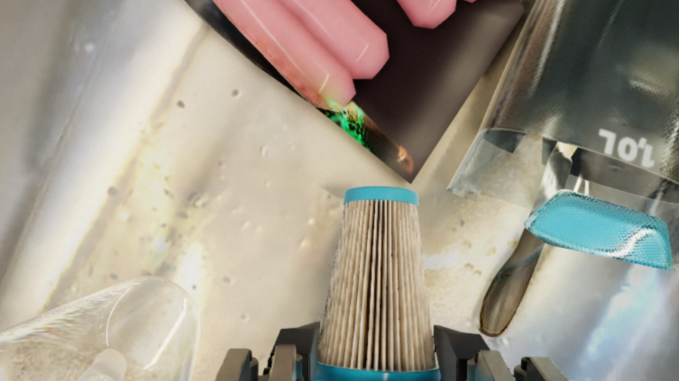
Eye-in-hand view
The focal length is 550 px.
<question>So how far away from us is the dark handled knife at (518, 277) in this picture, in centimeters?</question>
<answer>28.8 cm</answer>
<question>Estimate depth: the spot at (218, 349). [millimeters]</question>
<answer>290 mm</answer>
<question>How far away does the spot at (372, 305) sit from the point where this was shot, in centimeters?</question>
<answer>20.4 cm</answer>
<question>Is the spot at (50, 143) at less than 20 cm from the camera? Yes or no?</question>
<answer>no</answer>
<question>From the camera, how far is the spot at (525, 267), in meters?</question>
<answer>0.287 m</answer>
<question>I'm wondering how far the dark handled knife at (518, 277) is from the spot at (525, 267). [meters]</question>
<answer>0.007 m</answer>
